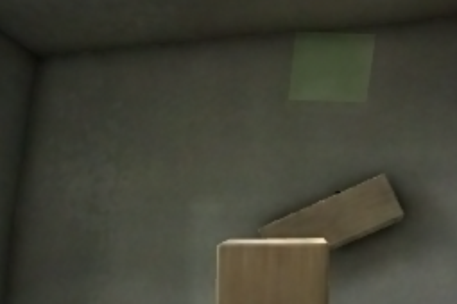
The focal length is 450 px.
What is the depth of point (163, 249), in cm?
26.8
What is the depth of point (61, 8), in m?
0.26
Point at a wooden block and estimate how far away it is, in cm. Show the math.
Location: (336, 219)
Opposite edges: (321, 200), (342, 246)
Apparent size = sqrt((342 - 321)**2 + (246 - 200)**2) = 51 px
Real size ~ 2.7 cm
Depth = focal length * real size / apparent size = 450 * 2.7 / 51 = 23.8 cm
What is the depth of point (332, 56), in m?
0.28
